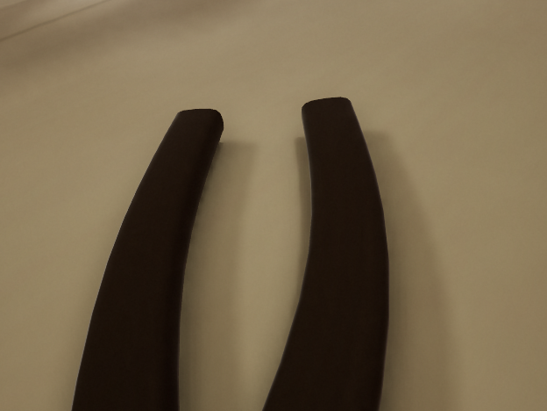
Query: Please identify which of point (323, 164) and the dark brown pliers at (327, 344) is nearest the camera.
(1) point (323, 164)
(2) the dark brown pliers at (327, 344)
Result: 2
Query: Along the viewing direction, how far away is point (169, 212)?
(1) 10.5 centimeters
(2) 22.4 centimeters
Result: 1
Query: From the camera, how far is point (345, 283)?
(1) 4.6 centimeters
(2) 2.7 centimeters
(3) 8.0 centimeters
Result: 3
